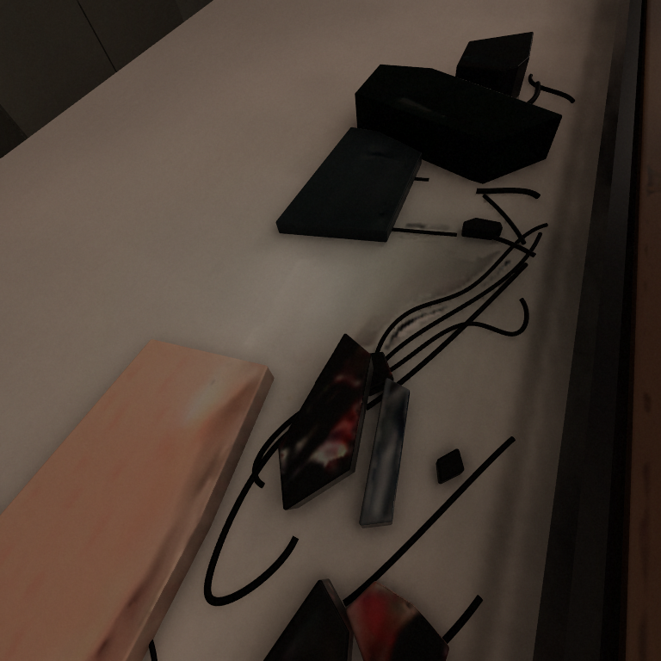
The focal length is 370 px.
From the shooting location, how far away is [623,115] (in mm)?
270

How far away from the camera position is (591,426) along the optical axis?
0.160m

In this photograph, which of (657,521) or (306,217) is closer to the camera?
(657,521)

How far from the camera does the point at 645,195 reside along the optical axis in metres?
0.226

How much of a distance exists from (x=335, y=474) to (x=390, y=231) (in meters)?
0.247

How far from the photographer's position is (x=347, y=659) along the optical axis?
18.4 centimetres

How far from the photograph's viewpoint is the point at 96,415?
0.289 metres

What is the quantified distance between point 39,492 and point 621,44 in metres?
0.602

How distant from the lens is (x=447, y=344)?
0.994 feet

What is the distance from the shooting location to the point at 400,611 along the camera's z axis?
0.202 m

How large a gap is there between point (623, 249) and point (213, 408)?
11.03 inches

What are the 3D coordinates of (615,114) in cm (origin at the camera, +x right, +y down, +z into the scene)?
(21.3, -16.1, 28.0)

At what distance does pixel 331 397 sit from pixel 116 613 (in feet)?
0.577

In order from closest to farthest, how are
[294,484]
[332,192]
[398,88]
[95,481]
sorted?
[294,484] < [95,481] < [332,192] < [398,88]

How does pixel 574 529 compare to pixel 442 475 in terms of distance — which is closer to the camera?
pixel 574 529

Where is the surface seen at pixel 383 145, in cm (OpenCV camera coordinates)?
(6.2, -21.7, 43.9)

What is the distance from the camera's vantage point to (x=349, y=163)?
43.0 centimetres
